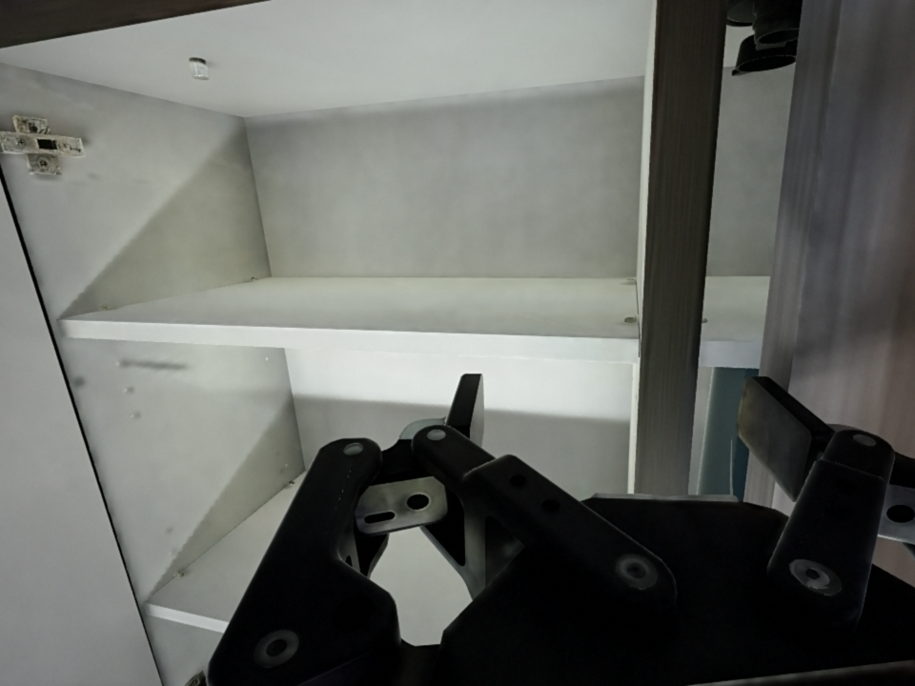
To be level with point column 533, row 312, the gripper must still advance 25.3 cm.
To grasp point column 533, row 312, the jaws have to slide left.
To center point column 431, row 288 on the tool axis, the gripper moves 14.0 cm to the left and 5.9 cm down.
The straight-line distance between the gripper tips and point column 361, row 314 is 32.1 cm.
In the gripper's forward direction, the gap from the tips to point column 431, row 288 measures 40.6 cm.
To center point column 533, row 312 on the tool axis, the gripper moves 1.8 cm to the left and 4.5 cm down.
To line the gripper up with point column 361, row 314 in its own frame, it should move 17.9 cm to the left and 5.1 cm down.
